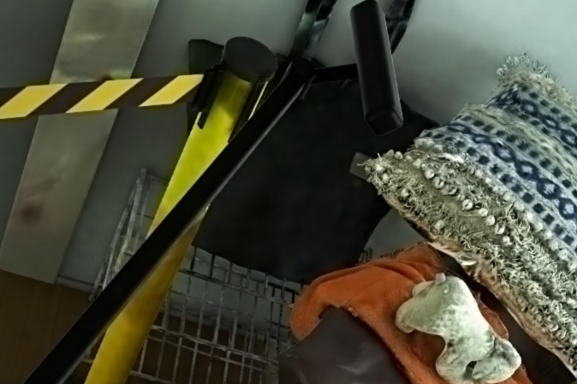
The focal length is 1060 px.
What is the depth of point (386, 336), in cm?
141.2
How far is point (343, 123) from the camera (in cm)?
186.4
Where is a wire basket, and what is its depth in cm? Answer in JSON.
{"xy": [181, 270], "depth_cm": 191.7}
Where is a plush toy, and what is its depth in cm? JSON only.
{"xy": [452, 321], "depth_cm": 137.1}
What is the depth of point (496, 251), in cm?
148.0
